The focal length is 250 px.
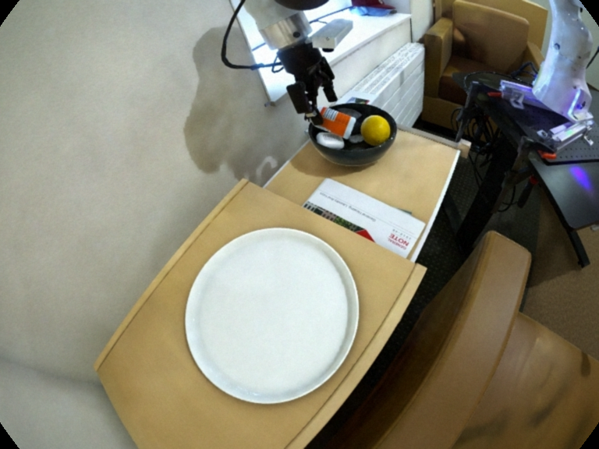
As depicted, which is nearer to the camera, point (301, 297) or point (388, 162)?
point (301, 297)

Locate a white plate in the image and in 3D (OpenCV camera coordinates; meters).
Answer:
(287,345), at (-0.016, 0.162, 0.303)

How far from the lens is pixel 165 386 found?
302 mm

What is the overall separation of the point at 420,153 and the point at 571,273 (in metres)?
1.291

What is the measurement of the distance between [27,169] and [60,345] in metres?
0.416

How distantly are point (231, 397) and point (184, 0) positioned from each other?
683 millimetres

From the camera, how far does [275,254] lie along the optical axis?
15.19 inches

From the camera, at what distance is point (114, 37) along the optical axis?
0.806ft

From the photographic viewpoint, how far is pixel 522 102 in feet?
1.406

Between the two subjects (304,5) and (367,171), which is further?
(367,171)

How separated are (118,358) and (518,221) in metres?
1.697

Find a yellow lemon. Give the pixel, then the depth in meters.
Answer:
(373, 136), 0.461 meters

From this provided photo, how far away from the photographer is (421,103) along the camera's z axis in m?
1.297

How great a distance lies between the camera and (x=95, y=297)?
40.7cm

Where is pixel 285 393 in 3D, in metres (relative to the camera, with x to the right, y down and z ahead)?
(-0.018, 0.216, 0.265)

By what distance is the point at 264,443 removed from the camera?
9.23 inches

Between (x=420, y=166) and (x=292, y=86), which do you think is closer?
(x=292, y=86)

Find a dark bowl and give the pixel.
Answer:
(365, 157)

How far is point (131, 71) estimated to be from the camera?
1.005 ft

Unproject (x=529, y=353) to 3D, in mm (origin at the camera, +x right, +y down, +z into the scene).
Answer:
(573, 321, 361)
